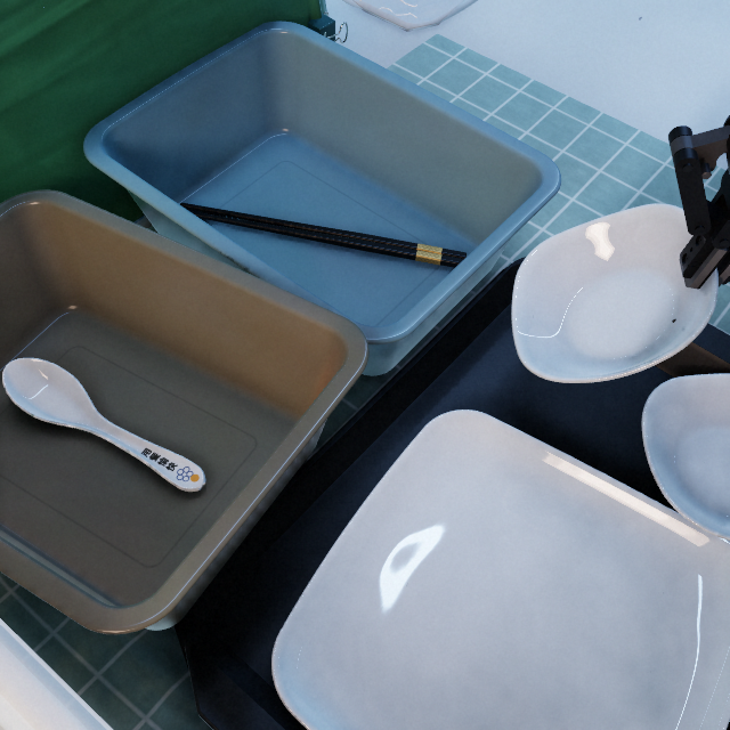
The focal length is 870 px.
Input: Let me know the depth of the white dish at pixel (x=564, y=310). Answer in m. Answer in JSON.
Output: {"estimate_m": 0.578}
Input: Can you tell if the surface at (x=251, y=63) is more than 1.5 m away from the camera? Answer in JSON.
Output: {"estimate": false}
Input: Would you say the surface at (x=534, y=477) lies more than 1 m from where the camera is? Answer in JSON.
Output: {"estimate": false}
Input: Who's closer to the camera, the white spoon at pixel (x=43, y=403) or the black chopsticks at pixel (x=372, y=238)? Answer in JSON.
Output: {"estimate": "white spoon"}
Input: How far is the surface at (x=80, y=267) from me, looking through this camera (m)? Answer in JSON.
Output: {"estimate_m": 0.635}
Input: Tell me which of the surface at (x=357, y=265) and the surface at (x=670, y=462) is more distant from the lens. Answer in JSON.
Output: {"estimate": "surface at (x=357, y=265)"}
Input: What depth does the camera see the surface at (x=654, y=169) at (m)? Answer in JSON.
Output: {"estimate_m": 0.783}
